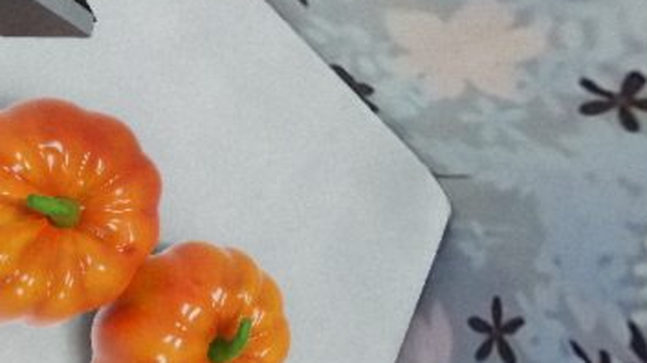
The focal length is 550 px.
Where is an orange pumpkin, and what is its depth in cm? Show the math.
Location: (30, 180)
Edge pixels: (3, 110), (72, 317)
Size in the image = √((72 − 3)² + (317 − 110)²) = 218 px
Physical size ≈ 7.6 cm
Distance = focal length × physical size ÷ size in the image = 550 × 7.6 ÷ 218 = 19.2 cm
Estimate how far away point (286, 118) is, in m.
0.332
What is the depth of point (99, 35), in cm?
26.6
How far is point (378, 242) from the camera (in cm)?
37.0
